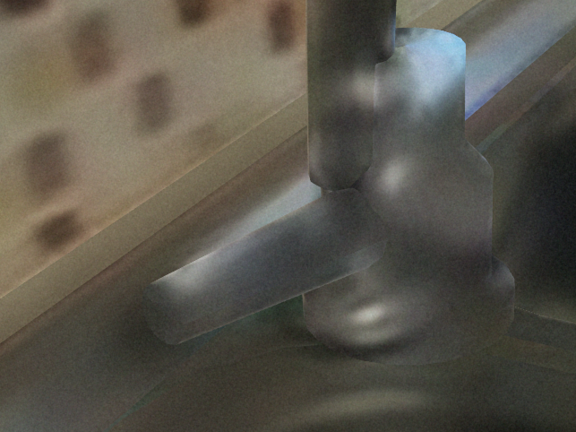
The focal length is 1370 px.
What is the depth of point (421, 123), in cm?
31.1
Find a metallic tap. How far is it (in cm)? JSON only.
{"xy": [423, 183], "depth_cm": 31.5}
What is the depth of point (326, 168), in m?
0.320
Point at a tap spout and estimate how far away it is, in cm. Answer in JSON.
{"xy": [337, 163], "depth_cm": 31.8}
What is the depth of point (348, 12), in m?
0.297
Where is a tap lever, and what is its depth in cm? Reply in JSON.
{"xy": [268, 269], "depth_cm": 29.6}
